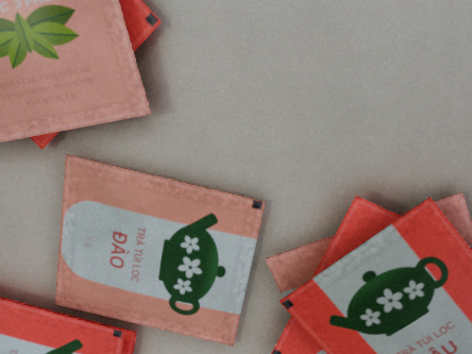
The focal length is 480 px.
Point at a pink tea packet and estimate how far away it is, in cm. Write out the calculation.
Pixel: (148, 224)
Edge pixels: (60, 229), (249, 273)
Size in the image = sqrt((249 - 60)^2 + (273 - 229)^2) = 194 px
True size: about 7.5 cm
Depth = focal length * true size / size in the image = 480 * 7.5 / 194 = 18.6 cm
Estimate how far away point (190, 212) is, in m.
0.178
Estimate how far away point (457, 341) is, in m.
0.172
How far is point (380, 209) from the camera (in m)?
0.166
